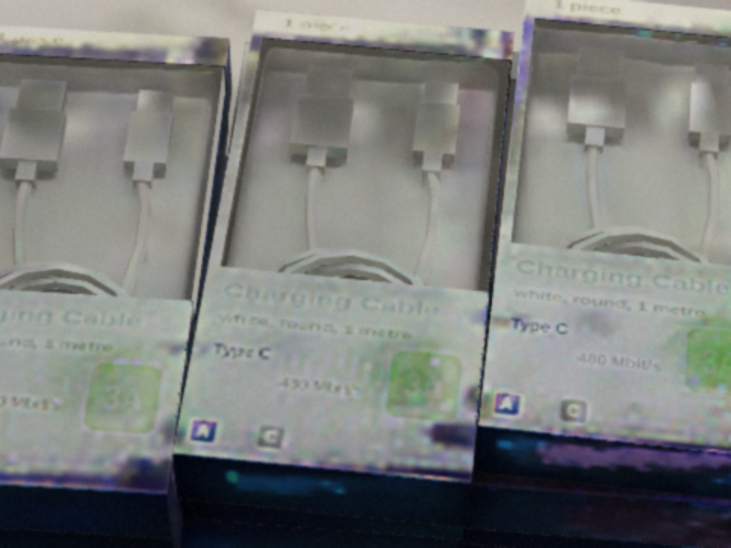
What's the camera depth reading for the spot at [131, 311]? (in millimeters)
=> 554 mm.
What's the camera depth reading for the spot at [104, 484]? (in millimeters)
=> 525 mm.
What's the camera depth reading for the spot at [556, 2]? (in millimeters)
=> 617 mm.
